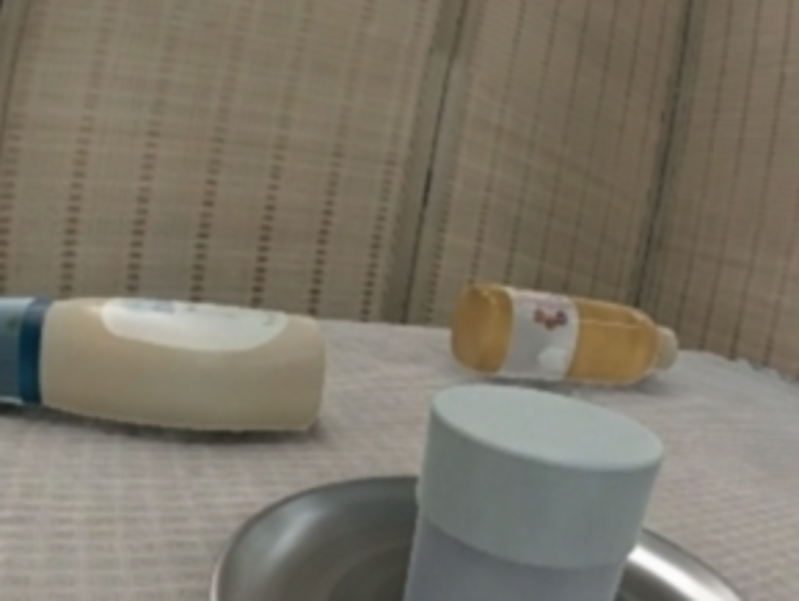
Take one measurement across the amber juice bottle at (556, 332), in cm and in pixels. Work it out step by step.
Physical size ≈ 5.8 cm
Edges: (552, 380), (560, 295)
Size in pixels = √((560 − 552)² + (380 − 295)²) = 85 px
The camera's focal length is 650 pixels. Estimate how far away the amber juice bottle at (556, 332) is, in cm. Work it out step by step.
Distance = focal length × physical size / size in pixels = 650 × 5.8 / 85 = 44.4 cm
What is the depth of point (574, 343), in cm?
43.4
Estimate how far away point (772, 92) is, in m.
0.802
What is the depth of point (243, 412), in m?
0.235
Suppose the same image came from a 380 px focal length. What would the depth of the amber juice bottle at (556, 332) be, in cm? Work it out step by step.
Distance = focal length × physical size / size in pixels = 380 × 5.8 / 85 = 25.9 cm
